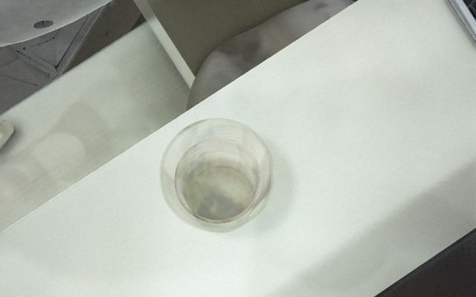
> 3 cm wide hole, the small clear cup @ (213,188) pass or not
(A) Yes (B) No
B
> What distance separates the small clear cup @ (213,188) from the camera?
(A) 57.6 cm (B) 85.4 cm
B
